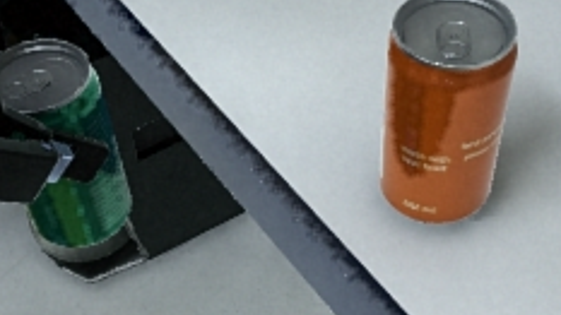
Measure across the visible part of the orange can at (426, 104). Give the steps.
Physical size: about 5.5 cm
Edge pixels: (383, 102), (505, 109)
Apparent size = sqrt((505 - 383)^2 + (109 - 102)^2) = 122 px
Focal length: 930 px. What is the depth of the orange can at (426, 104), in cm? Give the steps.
Distance = focal length * physical size / apparent size = 930 * 5.5 / 122 = 41.9 cm
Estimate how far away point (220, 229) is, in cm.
131.6
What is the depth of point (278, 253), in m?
1.29
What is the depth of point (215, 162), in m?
0.59
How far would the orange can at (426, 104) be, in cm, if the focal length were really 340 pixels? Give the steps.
Distance = focal length * physical size / apparent size = 340 * 5.5 / 122 = 15.3 cm
